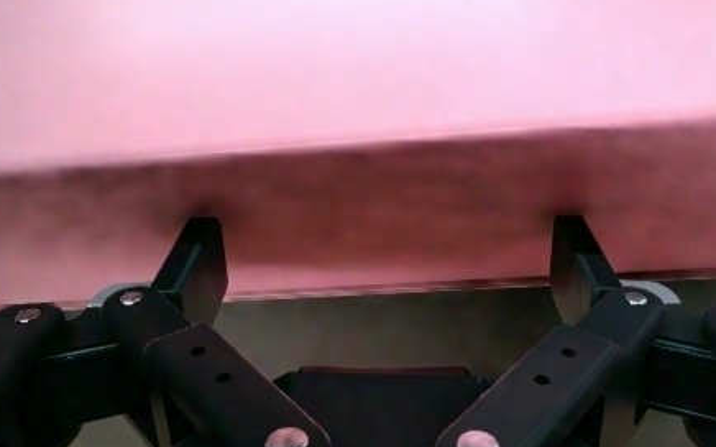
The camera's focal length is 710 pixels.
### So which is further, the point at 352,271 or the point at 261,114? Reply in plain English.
For the point at 352,271 versus the point at 261,114, the deeper object is the point at 352,271.

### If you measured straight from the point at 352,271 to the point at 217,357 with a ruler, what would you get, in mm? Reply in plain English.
The distance of the point at 352,271 from the point at 217,357 is about 108 millimetres.

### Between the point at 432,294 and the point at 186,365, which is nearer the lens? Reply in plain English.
Of the point at 186,365 and the point at 432,294, the camera is closer to the point at 186,365.

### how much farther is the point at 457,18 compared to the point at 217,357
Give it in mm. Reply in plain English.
With the point at 217,357 set to zero depth, the point at 457,18 sits at 30 millimetres.

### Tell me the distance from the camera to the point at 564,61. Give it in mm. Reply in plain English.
From the viewpoint of this photo, the point at 564,61 is 140 millimetres away.

